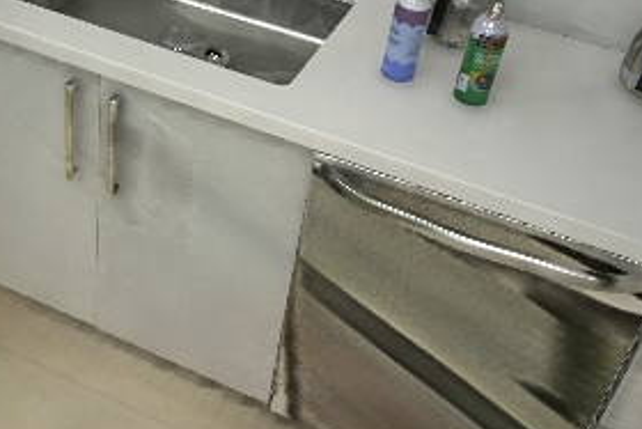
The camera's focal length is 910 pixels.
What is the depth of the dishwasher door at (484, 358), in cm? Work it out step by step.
Actual span ~ 59.4 cm
Opposite edges: (291, 291), (602, 399)
Span in pixels = sqrt((602 - 291)**2 + (399 - 291)**2) = 329 px
Depth = focal length * actual span / span in pixels = 910 * 59.4 / 329 = 164.3 cm
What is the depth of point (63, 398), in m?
2.113
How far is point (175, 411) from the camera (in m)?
2.112
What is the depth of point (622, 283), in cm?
143.7
